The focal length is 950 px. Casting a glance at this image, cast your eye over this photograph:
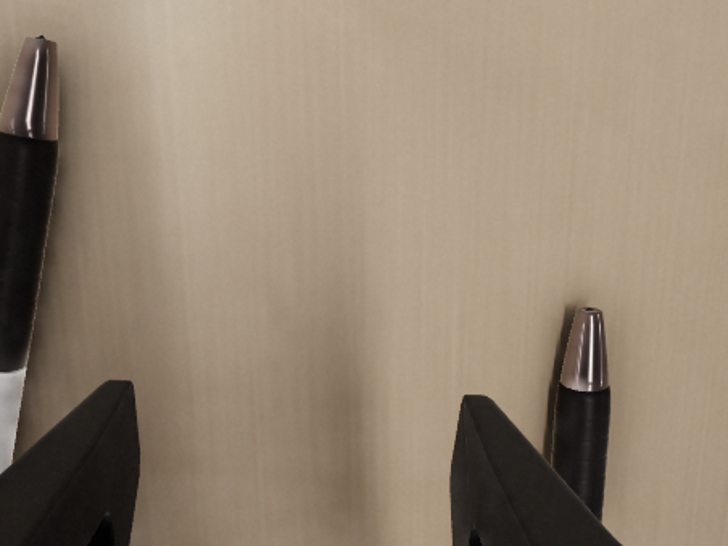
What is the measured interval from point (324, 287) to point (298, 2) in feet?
0.169

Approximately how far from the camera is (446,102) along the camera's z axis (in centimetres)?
17.6

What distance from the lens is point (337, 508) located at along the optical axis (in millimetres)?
190

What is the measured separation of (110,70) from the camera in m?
0.158

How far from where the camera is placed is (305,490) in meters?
0.187

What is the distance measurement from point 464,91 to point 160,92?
0.182 ft

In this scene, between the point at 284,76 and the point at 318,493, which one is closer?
the point at 284,76

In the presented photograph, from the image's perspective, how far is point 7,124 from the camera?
0.481 feet

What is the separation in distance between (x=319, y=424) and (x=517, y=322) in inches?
1.73

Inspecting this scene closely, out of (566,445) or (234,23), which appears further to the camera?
(566,445)

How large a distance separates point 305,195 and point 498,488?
0.307 ft

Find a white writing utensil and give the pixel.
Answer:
(16,166)

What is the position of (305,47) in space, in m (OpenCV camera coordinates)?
(-0.010, -0.039, 0.166)

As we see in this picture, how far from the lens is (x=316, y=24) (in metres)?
0.165

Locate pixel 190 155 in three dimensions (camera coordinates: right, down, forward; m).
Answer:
(-0.030, -0.020, 0.165)

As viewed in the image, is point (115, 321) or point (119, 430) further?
point (115, 321)

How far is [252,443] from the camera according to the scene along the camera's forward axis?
18.1 cm

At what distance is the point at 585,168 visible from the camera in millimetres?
187
